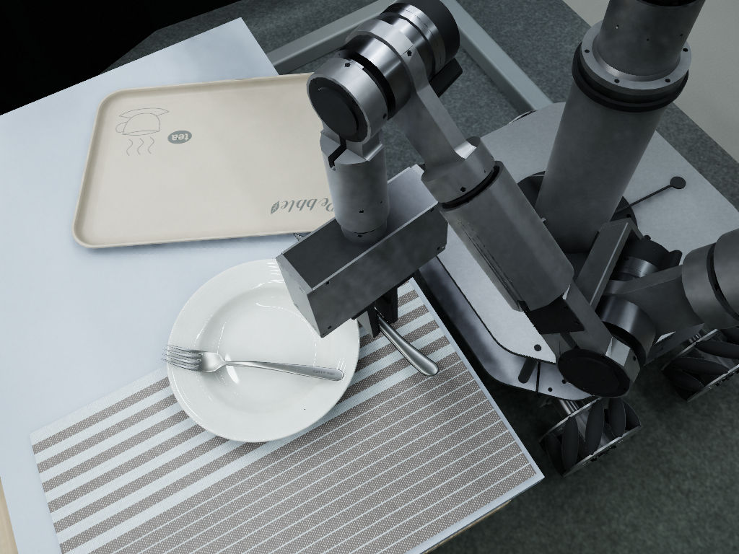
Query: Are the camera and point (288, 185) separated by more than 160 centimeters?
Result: no
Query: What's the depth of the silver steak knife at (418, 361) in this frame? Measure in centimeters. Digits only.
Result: 61.1
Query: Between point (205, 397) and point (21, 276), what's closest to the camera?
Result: point (205, 397)
